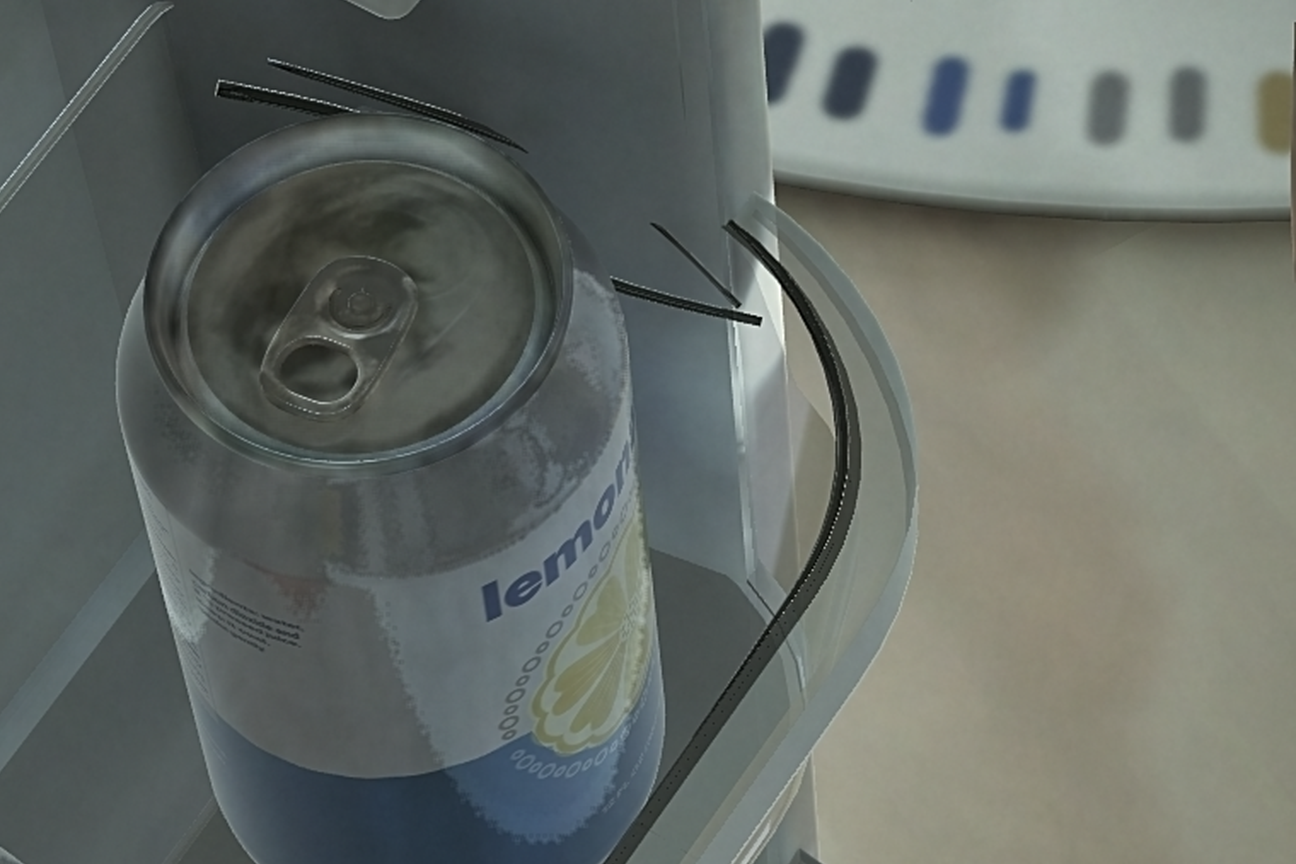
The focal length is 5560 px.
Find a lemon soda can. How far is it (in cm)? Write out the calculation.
Pixel: (343, 333)
Opposite edges: (160, 582), (639, 462)
Span in pixels = sqrt((639 - 160)**2 + (582 - 462)**2) = 494 px
Actual span ~ 6.4 cm
Distance = focal length * actual span / span in pixels = 5560 * 6.4 / 494 = 72.0 cm
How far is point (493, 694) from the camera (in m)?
0.726
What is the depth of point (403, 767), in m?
0.738
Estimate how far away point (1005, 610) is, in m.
2.055
